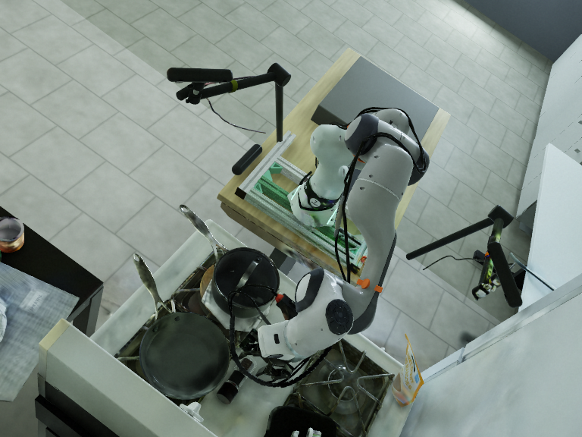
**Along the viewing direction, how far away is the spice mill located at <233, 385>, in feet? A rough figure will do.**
4 feet.

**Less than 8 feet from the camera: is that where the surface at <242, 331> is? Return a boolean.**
True

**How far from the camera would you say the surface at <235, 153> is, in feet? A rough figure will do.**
10 feet.

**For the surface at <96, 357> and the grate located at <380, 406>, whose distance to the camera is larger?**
The grate located at <380, 406>.

